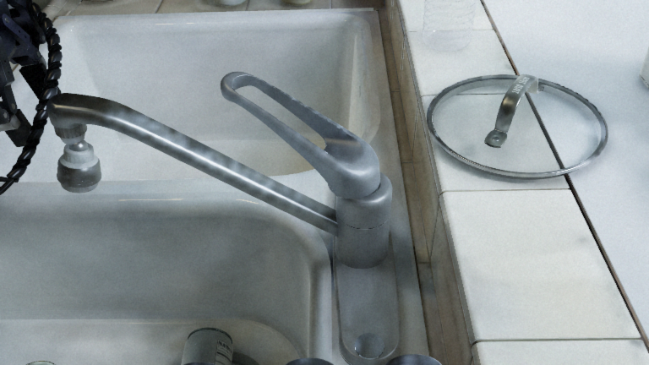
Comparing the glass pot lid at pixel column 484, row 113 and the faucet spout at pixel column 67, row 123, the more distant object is the glass pot lid.
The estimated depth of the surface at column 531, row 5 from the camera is 0.781 metres.
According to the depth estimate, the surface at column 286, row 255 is 0.641 metres from the camera.
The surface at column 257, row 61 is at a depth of 1.030 metres.
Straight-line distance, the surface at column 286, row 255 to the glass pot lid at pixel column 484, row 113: 0.260 metres.
